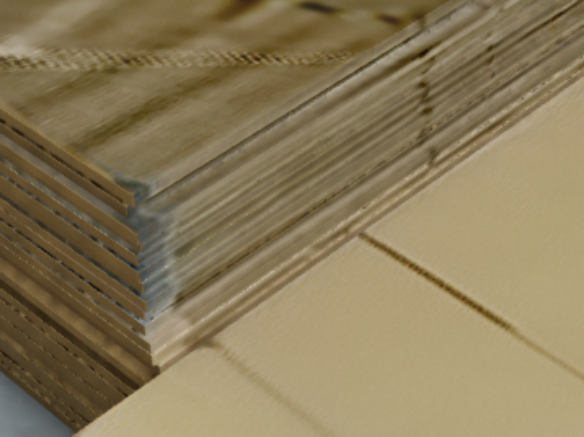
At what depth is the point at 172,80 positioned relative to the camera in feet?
3.324

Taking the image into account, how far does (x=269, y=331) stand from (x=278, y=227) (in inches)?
2.80

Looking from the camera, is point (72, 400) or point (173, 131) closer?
point (173, 131)

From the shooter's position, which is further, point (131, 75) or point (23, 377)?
point (23, 377)

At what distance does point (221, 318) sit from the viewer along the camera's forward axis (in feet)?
3.433

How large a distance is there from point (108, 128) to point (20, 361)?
280 millimetres

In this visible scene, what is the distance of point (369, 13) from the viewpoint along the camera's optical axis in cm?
106.7

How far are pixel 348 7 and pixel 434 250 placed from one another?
7.01 inches

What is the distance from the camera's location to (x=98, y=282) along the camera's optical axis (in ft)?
3.324

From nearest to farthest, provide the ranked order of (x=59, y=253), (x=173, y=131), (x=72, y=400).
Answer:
1. (x=173, y=131)
2. (x=59, y=253)
3. (x=72, y=400)

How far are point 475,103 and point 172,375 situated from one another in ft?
1.074

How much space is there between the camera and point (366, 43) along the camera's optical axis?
104.0cm

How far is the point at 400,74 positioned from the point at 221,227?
0.170 m

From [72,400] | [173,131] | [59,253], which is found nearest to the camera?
[173,131]

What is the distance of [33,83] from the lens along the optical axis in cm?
101.5

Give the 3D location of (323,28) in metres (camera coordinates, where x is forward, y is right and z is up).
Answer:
(1.055, 0.021, 0.128)

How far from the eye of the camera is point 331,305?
1052mm

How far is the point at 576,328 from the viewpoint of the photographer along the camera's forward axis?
1.028 metres

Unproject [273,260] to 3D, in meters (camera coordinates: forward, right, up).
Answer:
(1.059, -0.013, -0.028)

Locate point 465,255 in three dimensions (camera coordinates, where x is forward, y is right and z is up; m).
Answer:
(1.085, 0.120, -0.025)

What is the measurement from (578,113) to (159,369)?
398 mm

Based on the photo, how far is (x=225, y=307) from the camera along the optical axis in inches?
41.14

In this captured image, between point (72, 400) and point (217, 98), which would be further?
point (72, 400)
